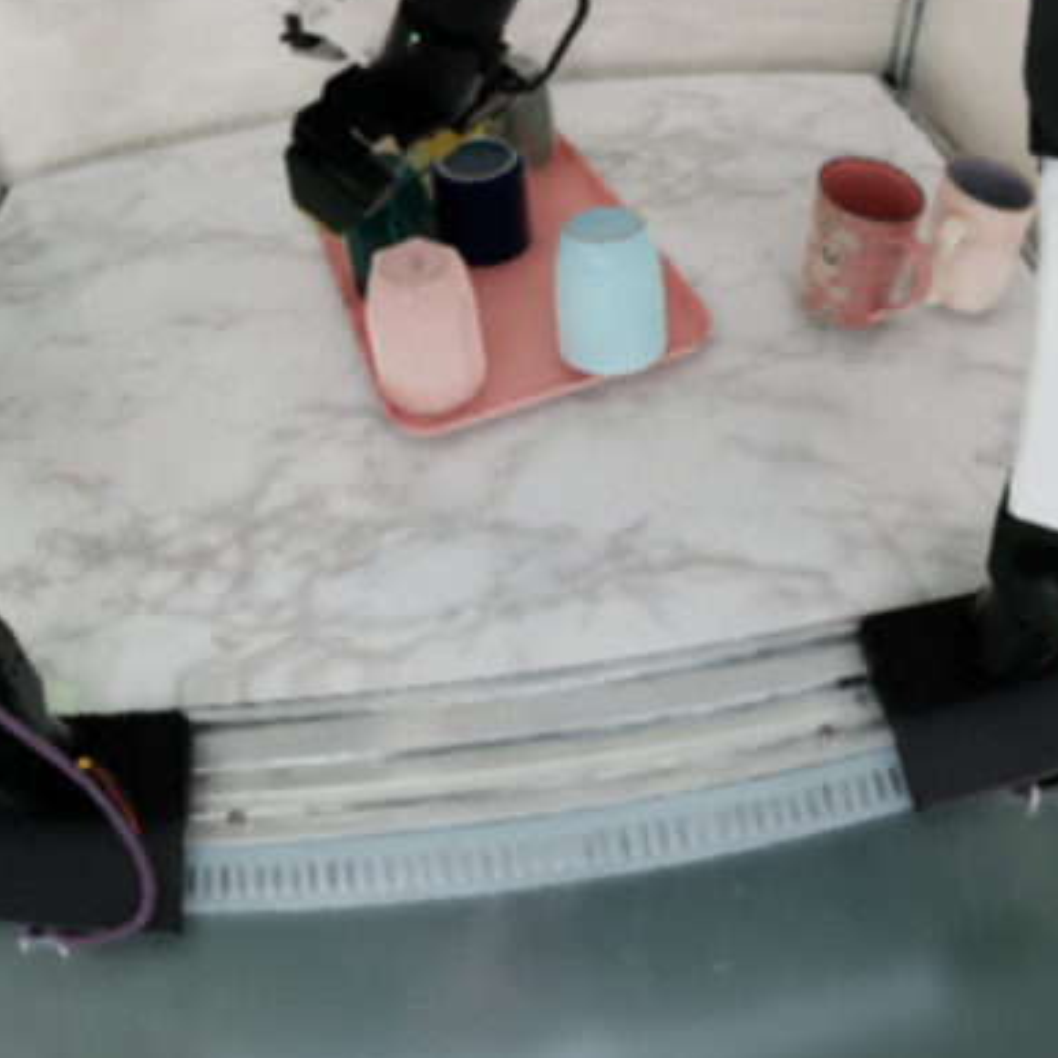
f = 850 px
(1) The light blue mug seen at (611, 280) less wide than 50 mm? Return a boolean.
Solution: false
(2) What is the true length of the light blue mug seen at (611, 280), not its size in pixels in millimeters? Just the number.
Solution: 121
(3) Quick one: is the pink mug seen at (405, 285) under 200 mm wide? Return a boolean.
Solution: true
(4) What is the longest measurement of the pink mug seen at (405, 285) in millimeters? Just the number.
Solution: 127
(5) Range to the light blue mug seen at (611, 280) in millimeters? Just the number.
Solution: 572
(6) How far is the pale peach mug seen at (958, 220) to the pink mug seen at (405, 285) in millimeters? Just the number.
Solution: 429
